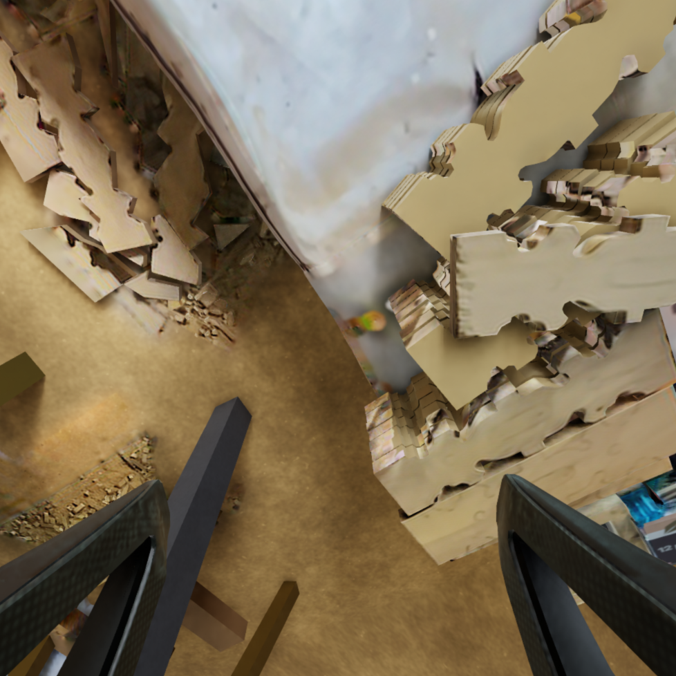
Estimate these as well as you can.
Question: What's the distance from my viewpoint to the notched strip at (646, 278)?
a) 0.378 m
b) 0.235 m
Answer: b

Question: Quick one: depth of the surface at (124, 538)?
a) 0.143 m
b) 0.075 m
Answer: b

Question: Please identify which of the surface at (102, 179) and the surface at (563, 231) is nearest the camera.
a) the surface at (102, 179)
b) the surface at (563, 231)
Answer: b

Question: Find the distance between the surface at (244, 429) and the notched strip at (646, 278).
a) 0.806 m
b) 0.321 m
c) 0.509 m
d) 1.278 m
Answer: c

